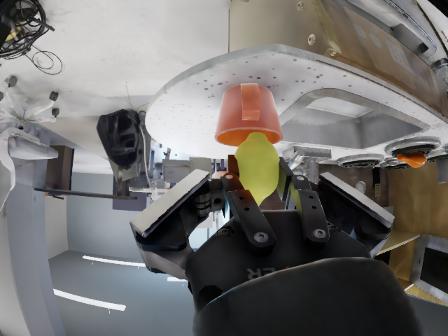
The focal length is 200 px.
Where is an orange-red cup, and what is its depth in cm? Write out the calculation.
Location: (234, 118)
Edge pixels: (218, 116), (277, 113)
Span in pixels = √((277 − 218)² + (116 − 113)²) = 59 px
Actual span ≈ 4.7 cm
Depth = focal length × actual span / span in pixels = 200 × 4.7 / 59 = 15.9 cm
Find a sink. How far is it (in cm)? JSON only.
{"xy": [362, 131], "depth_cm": 33.5}
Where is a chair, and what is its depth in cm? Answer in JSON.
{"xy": [31, 144], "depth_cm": 81.9}
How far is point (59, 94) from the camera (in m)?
1.036
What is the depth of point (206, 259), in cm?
7.0
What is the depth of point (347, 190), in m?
0.105
